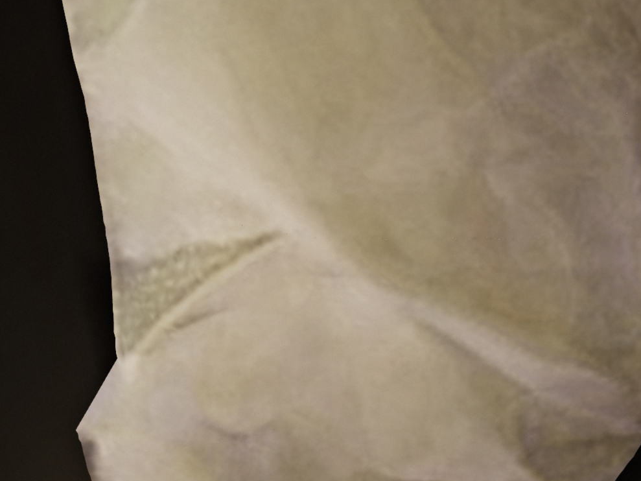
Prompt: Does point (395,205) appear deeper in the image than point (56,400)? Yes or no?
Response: No.

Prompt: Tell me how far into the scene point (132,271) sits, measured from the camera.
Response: 0.169m, roughly.

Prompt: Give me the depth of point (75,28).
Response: Depth: 0.152m.

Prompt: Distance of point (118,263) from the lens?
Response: 0.169m.

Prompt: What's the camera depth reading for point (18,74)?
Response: 0.163m from the camera.

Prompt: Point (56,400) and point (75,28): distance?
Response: approx 0.076m

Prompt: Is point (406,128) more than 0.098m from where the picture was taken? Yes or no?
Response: Yes.

